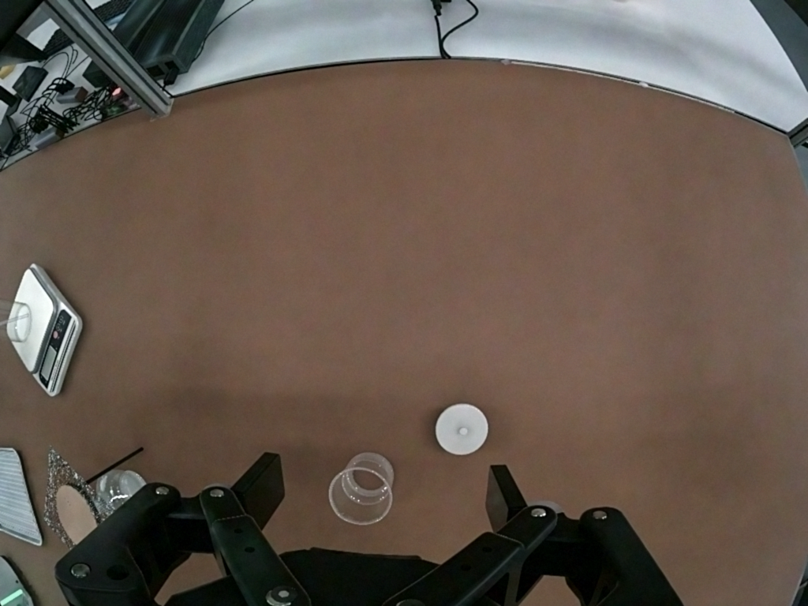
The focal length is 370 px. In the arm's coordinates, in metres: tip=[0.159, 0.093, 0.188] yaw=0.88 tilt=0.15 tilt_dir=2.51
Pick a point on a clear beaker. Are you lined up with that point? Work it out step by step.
Clear beaker: at (368, 503)
Spot straight below the gripper: (405, 407)
Gap right in the image ≈ -0.034 m
Gap up in the image ≈ -0.102 m
Image right, in the arm's axes = (cos(yaw), sin(yaw)) = (cos(0.88), sin(0.88)) = (0.637, 0.771)
Image up, in the arm's axes = (-sin(yaw), cos(yaw)) = (-0.771, 0.637)
Move = gap right · image right + gap up · image up = -0.034 · (0.637, 0.771) + (-0.102) · (-0.771, 0.637) = (0.057, -0.091) m
Target = tip + move = (0.159, 0.093) + (0.057, -0.091) = (0.216, 0.002) m
Distance to move = √(0.057² + (-0.091)²) = 0.107 m
Lined up (within 0.02 m)? 0.107 ≥ 0.02, so no
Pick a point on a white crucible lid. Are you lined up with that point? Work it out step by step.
White crucible lid: at (461, 432)
Spot straight below the gripper: (405, 407)
Gap right in the image ≈ 0.055 m
Gap up in the image ≈ -0.017 m
Image right, in the arm's axes = (cos(yaw), sin(yaw)) = (cos(0.88), sin(0.88)) = (0.637, 0.771)
Image up, in the arm's axes = (-sin(yaw), cos(yaw)) = (-0.771, 0.637)
Move = gap right · image right + gap up · image up = 0.055 · (0.637, 0.771) + (-0.017) · (-0.771, 0.637) = (0.048, 0.032) m
Target = tip + move = (0.159, 0.093) + (0.048, 0.032) = (0.207, 0.125) m
Distance to move = √(0.048² + 0.032²) = 0.058 m
Lined up (within 0.02 m)? 0.058 ≥ 0.02, so no
